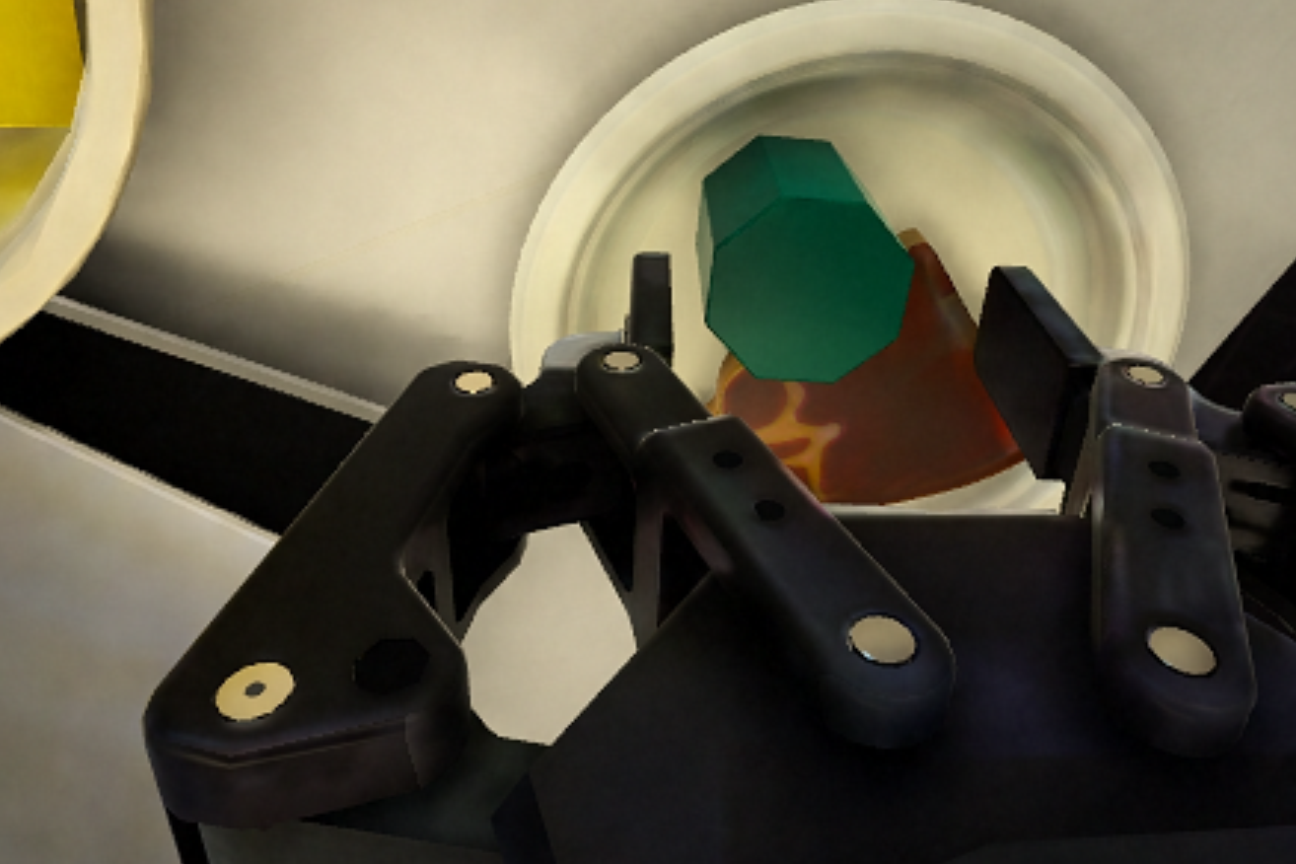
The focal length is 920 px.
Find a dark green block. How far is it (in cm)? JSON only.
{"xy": [809, 273], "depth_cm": 16.9}
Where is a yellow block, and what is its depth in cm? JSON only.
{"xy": [25, 60], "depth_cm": 15.5}
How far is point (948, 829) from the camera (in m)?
0.067
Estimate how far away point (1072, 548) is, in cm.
9.7
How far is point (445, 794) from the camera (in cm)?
7.5
